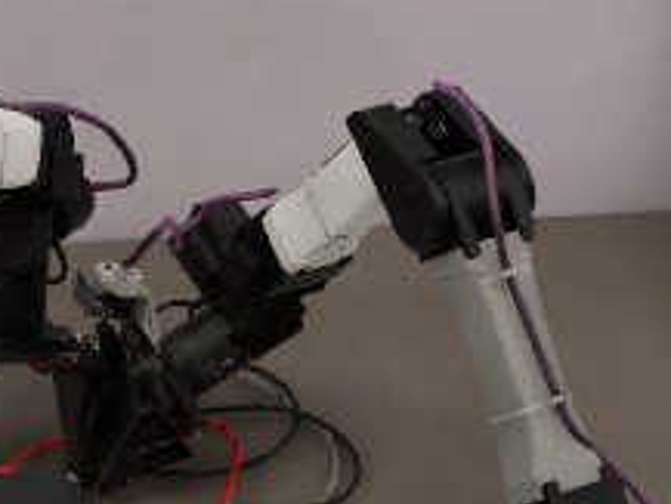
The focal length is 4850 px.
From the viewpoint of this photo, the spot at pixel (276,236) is 3.74 metres away.
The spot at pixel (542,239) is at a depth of 4.28 metres.
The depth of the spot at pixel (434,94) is 3.62 metres.
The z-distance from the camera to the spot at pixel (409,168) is 3.55 metres.
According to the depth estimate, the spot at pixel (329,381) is 4.03 metres from the camera.
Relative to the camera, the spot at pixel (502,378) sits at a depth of 3.55 metres.
